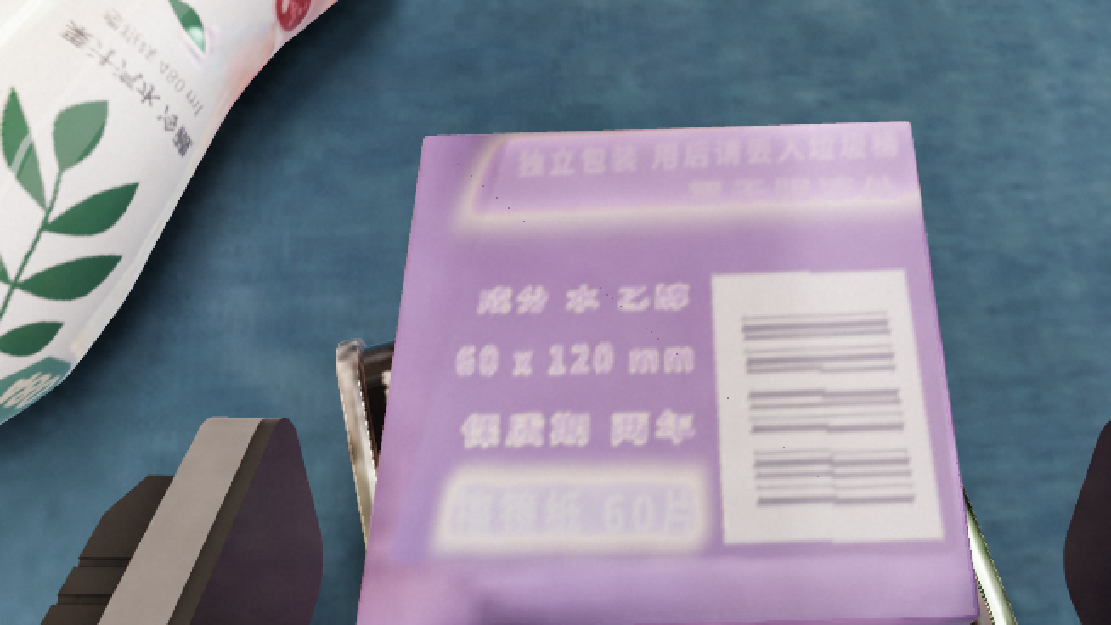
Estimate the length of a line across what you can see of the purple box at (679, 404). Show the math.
True size ~ 6.8 cm
Endpoints: (385, 413), (949, 396)
Apparent size = sqrt((949 - 385)**2 + (413 - 396)**2) = 564 px
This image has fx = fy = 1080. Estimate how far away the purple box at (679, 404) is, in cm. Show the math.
Depth = focal length * true size / apparent size = 1080 * 6.8 / 564 = 13.0 cm
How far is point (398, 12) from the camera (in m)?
0.277
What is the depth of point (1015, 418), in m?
0.233
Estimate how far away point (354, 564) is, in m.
0.219
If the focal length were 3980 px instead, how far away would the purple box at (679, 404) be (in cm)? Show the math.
Depth = focal length * true size / apparent size = 3980 * 6.8 / 564 = 48.0 cm
